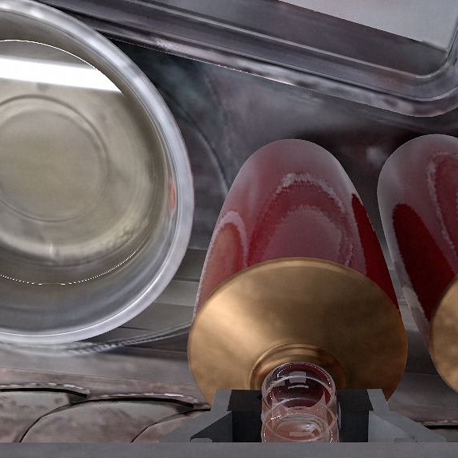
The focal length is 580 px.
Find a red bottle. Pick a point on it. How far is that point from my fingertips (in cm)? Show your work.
Where the fingertips would meet: at (298, 408), depth: about 18.8 cm
Red bottle: at (283, 293), depth: about 18.8 cm
Ahead = object depth - fingertip depth = 18.8 - 18.8 = 0.0 cm
Right of the fingertips: about -0.5 cm
Down from the fingertips: about -3.7 cm
Total distance = sqrt(ahead^2 + right^2 + down^2) = sqrt(0.0^2 + (-0.5)^2 + (-3.7)^2) = 3.7 cm
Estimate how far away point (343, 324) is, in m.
0.189
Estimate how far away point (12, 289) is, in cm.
37.8
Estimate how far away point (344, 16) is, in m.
0.332
